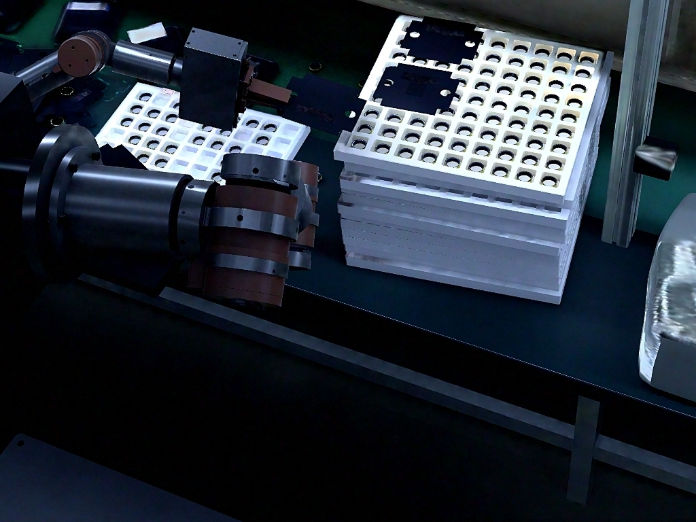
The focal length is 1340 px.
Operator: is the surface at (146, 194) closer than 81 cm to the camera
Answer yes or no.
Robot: no
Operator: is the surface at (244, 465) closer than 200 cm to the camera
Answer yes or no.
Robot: no
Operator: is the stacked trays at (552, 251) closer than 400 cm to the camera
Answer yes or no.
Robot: yes
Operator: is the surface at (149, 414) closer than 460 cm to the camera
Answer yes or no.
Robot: yes
